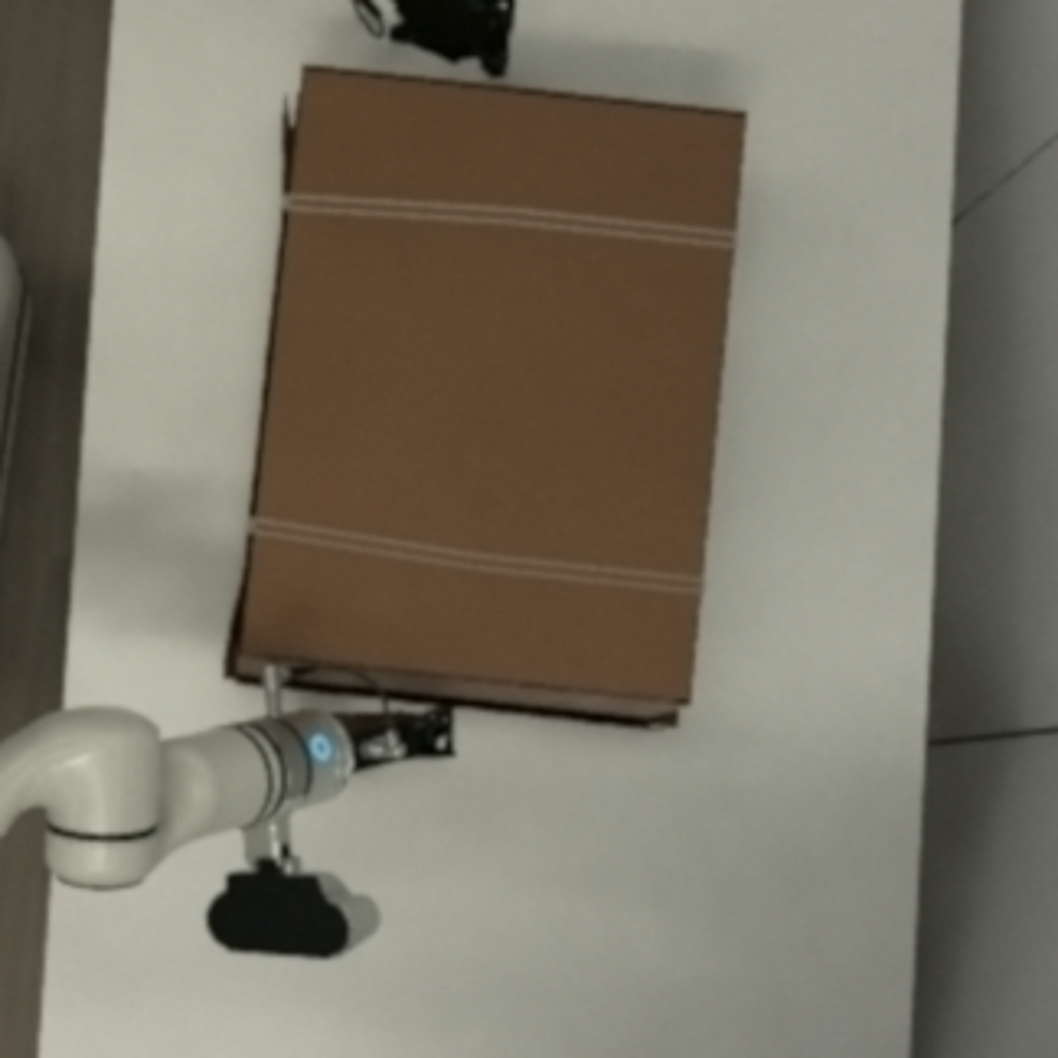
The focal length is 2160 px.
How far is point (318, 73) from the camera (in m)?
1.360
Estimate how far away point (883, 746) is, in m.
1.489
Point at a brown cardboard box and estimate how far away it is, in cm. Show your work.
Pixel: (488, 543)
Edge pixels: (265, 374), (717, 423)
Apparent size = sqrt((717 - 265)^2 + (423 - 374)^2) = 455 px
Real size: about 28.5 cm
Distance = focal length * real size / apparent size = 2160 * 28.5 / 455 = 135.3 cm
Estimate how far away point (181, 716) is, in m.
1.487
